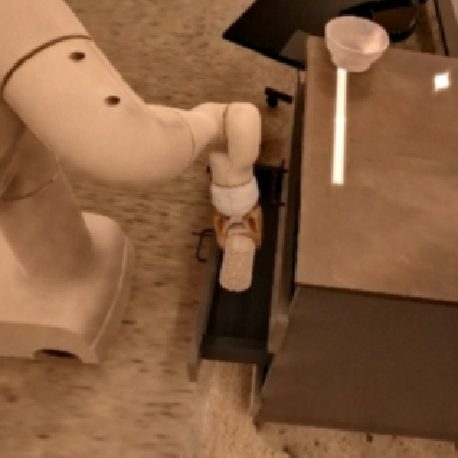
What is the Euclidean distance between the black side table at x=265, y=32 and the white bowl at x=350, y=51, in feet? Round it. Format: JSON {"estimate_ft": 2}
Find the distance between the black side table at x=265, y=32 and the camera. I need it in feet. Round it. Format: JSON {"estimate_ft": 4}
How far back from the lens is the white bowl, in feet? Round it. Format: JSON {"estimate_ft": 3}
Is the white bowl more than 0.81 feet wide, edge to edge? Format: JSON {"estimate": false}
